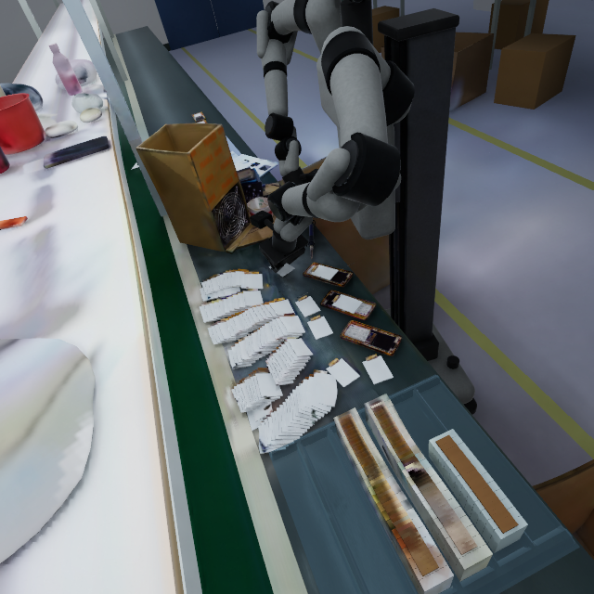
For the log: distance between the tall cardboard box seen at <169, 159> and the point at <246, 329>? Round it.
Approximately 0.47 m
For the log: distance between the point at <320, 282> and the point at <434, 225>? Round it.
Approximately 0.35 m
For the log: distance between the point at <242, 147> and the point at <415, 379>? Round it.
Approximately 1.32 m
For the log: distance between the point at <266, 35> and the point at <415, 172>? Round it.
Approximately 0.54 m
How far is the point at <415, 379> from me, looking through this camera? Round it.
Approximately 0.80 m
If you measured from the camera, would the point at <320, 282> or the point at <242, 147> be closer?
The point at <320, 282>
